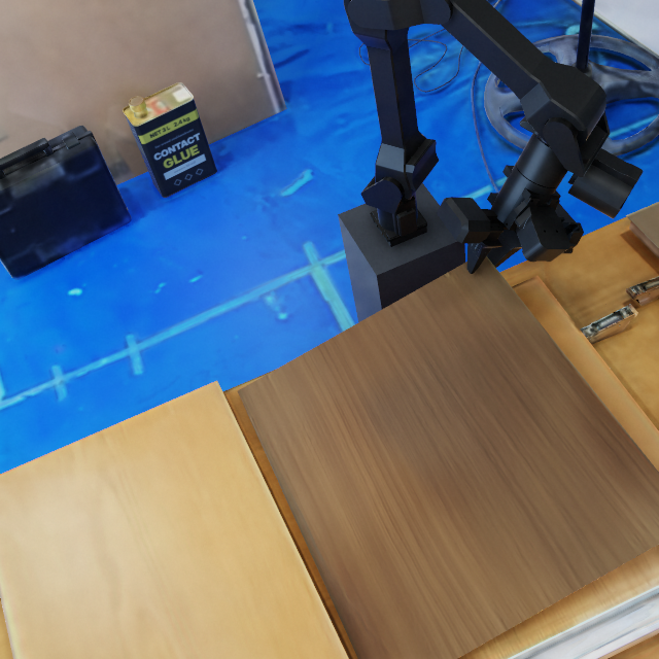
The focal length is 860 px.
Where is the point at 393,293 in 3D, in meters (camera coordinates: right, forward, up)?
(0.094, 1.259, 0.052)

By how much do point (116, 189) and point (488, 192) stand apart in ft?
3.037

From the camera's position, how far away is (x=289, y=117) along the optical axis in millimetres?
2410

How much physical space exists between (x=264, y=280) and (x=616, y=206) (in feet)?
3.923

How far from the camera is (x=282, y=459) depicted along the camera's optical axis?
1.039 meters

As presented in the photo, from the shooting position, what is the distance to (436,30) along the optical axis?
8.365ft

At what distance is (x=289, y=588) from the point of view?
932mm

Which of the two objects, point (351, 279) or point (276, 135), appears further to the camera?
point (276, 135)

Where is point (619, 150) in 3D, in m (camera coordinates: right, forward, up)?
(0.713, 2.114, 0.440)

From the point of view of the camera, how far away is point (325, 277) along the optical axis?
204.1cm

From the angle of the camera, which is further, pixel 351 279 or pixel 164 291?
pixel 164 291

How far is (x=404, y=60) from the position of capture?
1023 millimetres

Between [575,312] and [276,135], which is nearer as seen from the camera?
[575,312]

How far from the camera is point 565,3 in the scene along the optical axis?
2534 millimetres

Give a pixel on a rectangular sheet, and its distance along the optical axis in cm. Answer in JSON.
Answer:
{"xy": [475, 525], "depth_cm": 92.5}

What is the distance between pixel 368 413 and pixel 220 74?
1530 mm

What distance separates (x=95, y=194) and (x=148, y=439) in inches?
47.15

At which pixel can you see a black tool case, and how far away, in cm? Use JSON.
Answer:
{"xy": [51, 187], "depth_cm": 203.9}

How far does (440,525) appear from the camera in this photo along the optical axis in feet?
3.071
